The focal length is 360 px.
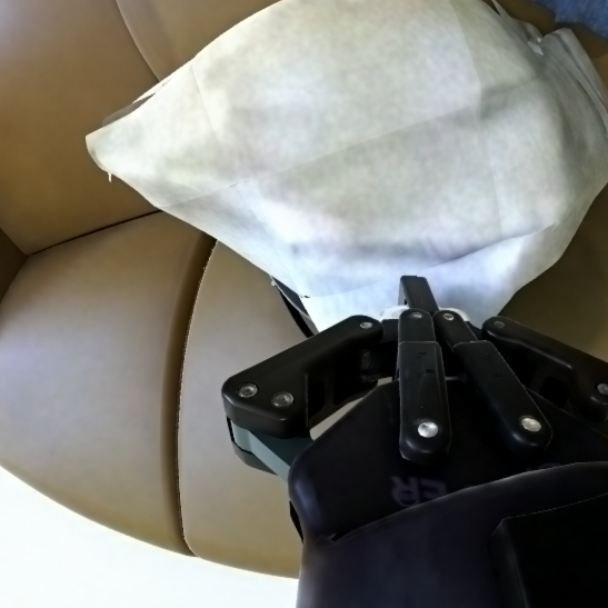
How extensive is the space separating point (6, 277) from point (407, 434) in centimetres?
89.2

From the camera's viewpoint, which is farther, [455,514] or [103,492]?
[103,492]

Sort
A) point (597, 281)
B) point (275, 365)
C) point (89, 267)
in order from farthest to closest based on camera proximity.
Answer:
point (89, 267) → point (597, 281) → point (275, 365)

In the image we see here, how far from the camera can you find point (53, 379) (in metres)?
0.396

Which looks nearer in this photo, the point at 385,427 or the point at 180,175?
the point at 385,427

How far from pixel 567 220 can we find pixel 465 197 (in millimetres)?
63

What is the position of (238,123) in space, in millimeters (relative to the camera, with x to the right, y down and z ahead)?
(-31, -79, 146)

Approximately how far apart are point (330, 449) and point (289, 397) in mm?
17

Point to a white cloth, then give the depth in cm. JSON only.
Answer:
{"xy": [455, 112], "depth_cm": 13.7}

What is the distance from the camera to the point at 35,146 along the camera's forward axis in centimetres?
44.1

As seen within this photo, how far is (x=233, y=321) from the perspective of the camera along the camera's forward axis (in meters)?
0.344

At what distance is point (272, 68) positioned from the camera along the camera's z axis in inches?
5.25

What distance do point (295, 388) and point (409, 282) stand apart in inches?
3.32

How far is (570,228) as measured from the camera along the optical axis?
15.8 centimetres

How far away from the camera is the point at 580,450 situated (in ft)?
0.213

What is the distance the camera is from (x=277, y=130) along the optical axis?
0.477ft

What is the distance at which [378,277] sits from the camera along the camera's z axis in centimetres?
18.5

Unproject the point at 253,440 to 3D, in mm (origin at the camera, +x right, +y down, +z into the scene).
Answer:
(-13, 35, 90)
